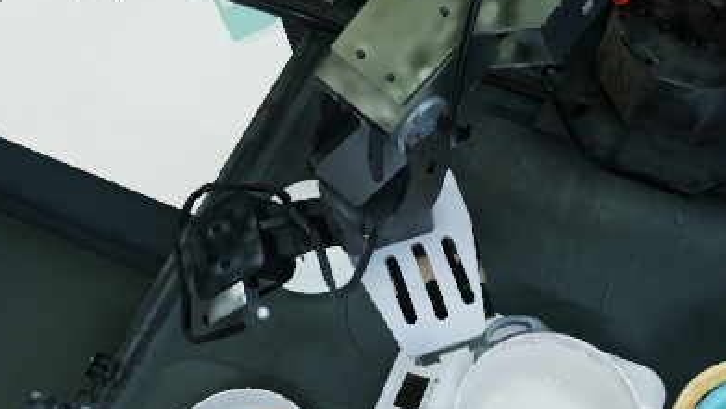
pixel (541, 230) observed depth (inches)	27.9
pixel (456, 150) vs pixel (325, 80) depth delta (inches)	15.3
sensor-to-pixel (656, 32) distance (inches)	26.2
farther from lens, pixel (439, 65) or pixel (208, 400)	pixel (208, 400)
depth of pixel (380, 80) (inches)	13.7
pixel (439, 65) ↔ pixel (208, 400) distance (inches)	15.0
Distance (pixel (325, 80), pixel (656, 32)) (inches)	15.4
